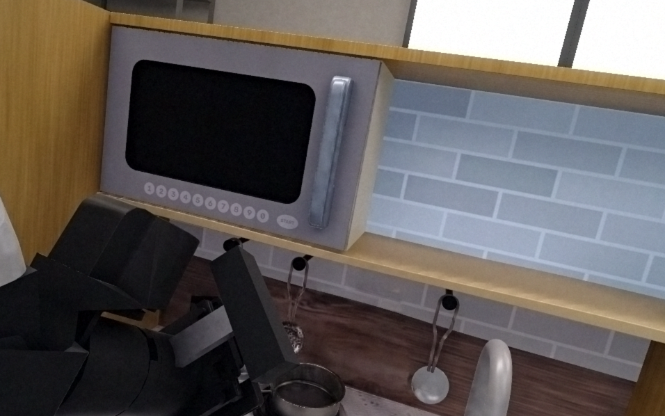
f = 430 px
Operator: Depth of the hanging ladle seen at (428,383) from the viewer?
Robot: It's about 55.1 cm away.
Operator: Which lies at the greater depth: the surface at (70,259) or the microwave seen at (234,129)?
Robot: The microwave seen at (234,129) is deeper.
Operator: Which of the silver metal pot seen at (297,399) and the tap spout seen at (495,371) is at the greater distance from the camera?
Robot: It would be the silver metal pot.
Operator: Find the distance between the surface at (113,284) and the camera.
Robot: It's 22.9 cm away.
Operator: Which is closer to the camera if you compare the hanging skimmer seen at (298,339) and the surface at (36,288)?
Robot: The surface at (36,288) is in front.
